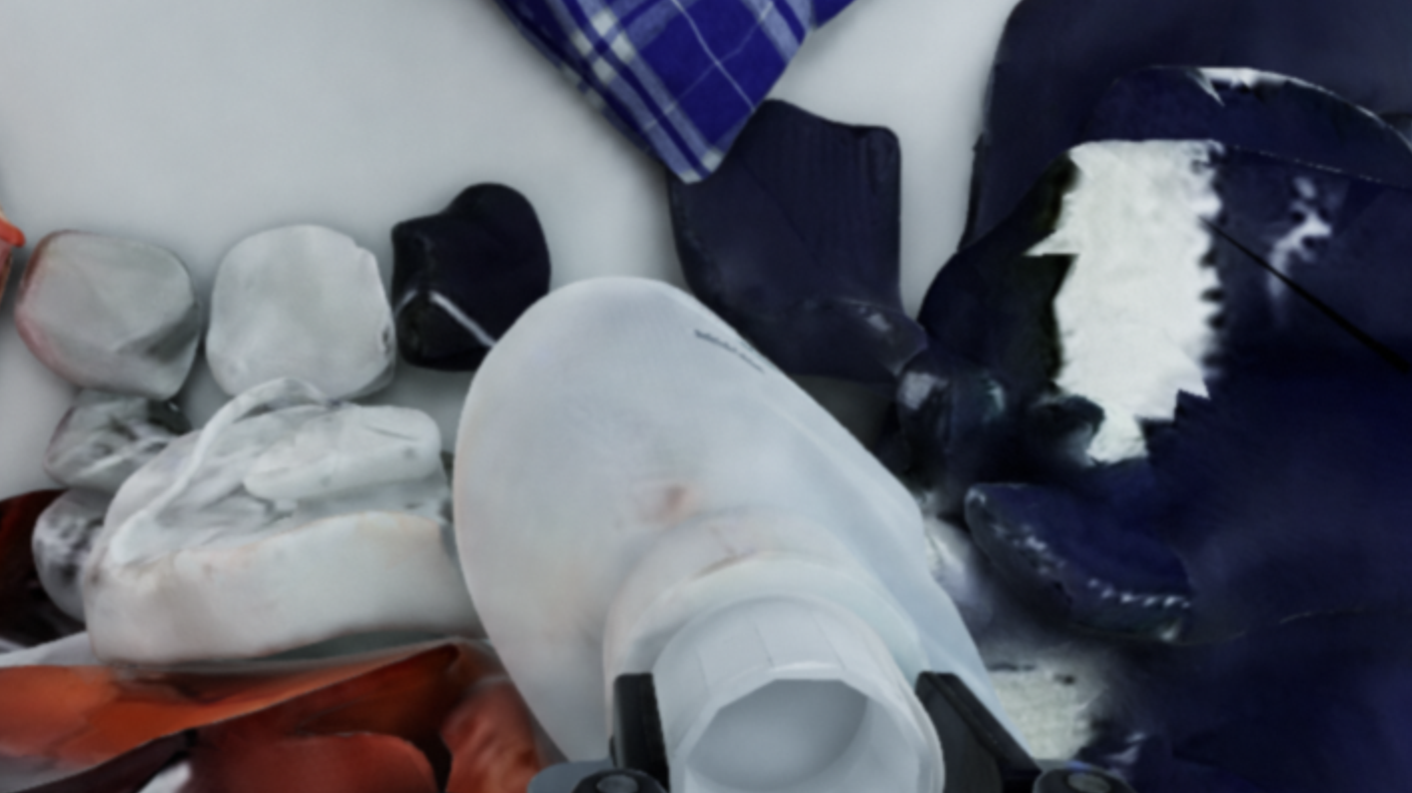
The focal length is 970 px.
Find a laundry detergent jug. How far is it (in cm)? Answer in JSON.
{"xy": [676, 484], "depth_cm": 20.2}
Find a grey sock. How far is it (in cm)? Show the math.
Location: (106, 314)
Edge pixels: (93, 391), (121, 238)
Apparent size = sqrt((121 - 93)^2 + (391 - 238)^2) = 156 px
True size ≈ 6.9 cm
Depth = focal length * true size / apparent size = 970 * 6.9 / 156 = 42.9 cm
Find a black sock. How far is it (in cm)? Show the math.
Location: (466, 248)
Edge pixels: (471, 185), (471, 371)
Apparent size = 371 - 185 = 186 px
True size ≈ 8.2 cm
Depth = focal length * true size / apparent size = 970 * 8.2 / 186 = 42.8 cm
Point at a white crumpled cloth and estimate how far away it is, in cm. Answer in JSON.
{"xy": [318, 506], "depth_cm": 33.2}
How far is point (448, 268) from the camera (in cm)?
40.7
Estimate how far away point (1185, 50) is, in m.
0.404
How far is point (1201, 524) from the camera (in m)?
0.342
